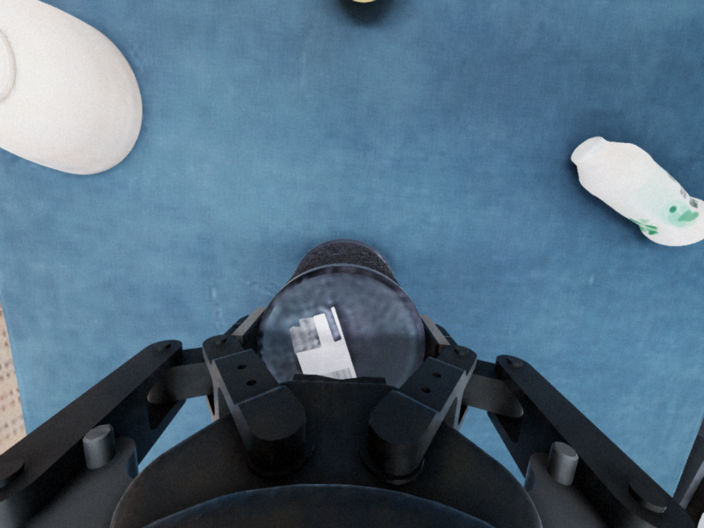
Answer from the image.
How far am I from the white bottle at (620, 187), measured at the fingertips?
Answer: 23.1 centimeters
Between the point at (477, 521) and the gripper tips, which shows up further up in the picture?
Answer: the gripper tips
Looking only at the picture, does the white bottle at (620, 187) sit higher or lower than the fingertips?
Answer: higher
